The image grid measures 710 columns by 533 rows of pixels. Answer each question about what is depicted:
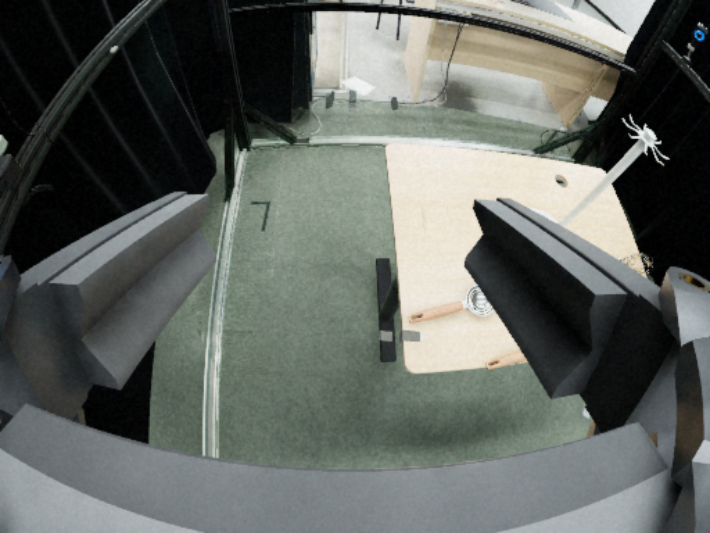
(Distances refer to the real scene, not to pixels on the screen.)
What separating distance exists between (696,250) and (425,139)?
5.345 feet

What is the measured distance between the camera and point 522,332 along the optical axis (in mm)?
62

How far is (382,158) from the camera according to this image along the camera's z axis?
1.703m

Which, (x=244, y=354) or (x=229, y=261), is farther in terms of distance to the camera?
(x=229, y=261)

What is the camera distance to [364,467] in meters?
1.106

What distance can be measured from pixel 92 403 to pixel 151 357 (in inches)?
18.83

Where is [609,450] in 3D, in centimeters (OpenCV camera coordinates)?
(1.8, 1.3, 1.6)

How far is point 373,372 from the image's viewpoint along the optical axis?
126.1cm

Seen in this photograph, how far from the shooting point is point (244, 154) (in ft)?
5.369

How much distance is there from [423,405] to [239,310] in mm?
843

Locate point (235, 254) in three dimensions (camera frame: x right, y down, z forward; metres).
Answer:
(-0.537, -0.053, 1.435)

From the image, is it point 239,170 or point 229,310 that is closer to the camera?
point 229,310

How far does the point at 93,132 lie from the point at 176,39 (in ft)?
2.247

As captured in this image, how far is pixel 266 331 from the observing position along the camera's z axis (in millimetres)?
1305

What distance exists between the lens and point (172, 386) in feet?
3.866

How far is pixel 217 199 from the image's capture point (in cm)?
155.3

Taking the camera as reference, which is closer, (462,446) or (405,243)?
(405,243)

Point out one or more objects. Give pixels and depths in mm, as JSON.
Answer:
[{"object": "brown-handled kitchen utensil", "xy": [479, 300], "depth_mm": 695}]
